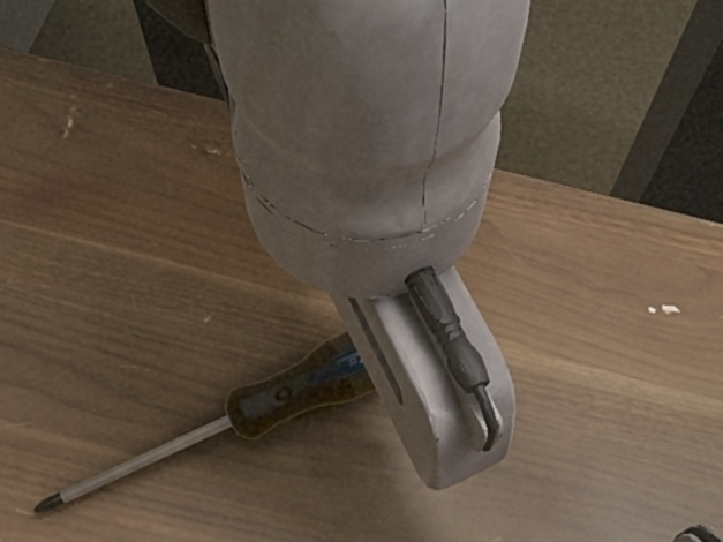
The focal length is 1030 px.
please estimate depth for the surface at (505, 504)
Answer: around 52.1 centimeters
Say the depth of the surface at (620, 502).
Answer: around 52.1 centimeters
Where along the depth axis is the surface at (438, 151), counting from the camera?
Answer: around 28.5 centimeters
